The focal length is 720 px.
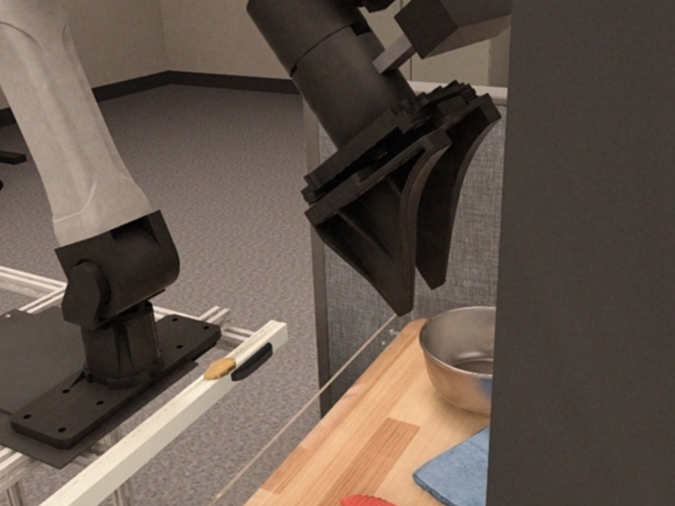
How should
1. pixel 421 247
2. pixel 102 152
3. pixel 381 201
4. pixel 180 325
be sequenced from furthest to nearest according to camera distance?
1. pixel 180 325
2. pixel 102 152
3. pixel 421 247
4. pixel 381 201

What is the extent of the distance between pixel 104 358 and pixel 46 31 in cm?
27.1

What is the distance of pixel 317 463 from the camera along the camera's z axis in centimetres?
56.4

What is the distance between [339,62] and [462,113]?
2.92 inches

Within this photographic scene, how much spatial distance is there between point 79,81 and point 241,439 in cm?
110.6

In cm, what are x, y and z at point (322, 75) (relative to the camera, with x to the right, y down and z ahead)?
(-0.8, -10.0, 40.6)

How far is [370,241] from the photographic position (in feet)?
1.380

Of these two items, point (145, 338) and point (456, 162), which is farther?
point (145, 338)

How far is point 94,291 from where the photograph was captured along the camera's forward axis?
57.9 cm

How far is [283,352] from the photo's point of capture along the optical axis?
1.863 meters

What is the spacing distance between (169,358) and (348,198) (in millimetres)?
343

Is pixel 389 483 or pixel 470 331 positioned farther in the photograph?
pixel 470 331

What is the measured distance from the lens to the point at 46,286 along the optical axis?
2.986ft

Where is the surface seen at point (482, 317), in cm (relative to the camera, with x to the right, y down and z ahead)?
(13.8, 6.2, 68.2)

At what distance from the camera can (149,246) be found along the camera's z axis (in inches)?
23.73

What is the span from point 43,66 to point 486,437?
0.447 meters

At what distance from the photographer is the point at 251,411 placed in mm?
1638

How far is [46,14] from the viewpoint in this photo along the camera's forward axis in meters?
0.565

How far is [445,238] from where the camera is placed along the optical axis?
1.493 feet

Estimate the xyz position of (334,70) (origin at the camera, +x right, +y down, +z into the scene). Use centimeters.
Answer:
(-0.2, -10.2, 40.3)

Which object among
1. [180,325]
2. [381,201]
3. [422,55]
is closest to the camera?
[422,55]

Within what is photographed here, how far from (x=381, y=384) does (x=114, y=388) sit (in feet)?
0.765

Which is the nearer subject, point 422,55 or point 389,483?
point 422,55
